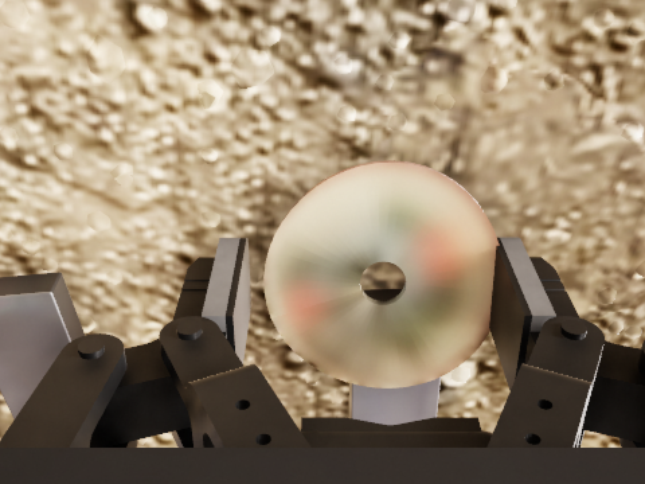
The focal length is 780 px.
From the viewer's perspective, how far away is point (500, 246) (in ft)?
0.618

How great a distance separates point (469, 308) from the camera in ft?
0.640

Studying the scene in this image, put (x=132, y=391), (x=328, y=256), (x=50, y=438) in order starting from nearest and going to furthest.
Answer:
1. (x=50, y=438)
2. (x=132, y=391)
3. (x=328, y=256)

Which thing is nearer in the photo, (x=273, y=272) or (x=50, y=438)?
(x=50, y=438)

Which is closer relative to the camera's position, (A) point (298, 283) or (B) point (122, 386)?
(B) point (122, 386)

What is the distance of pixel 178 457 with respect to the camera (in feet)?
0.118

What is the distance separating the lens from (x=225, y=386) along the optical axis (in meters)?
0.134

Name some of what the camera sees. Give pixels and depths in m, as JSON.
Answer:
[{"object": "worn cutting disc", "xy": [308, 246], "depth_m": 0.190}]

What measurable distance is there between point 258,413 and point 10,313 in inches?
3.82

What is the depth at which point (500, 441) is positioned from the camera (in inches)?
4.81

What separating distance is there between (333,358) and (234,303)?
0.044 metres

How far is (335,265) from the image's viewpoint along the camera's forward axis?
191 mm

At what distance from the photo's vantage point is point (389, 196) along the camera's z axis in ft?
0.606

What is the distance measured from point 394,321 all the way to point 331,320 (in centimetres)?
1.6

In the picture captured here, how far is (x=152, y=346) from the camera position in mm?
160

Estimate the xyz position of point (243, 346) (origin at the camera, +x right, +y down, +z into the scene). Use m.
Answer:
(-0.019, 0.025, 0.186)

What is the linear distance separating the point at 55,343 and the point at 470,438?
118 millimetres

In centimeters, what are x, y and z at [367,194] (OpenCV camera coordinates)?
(1.1, -1.1, 18.5)
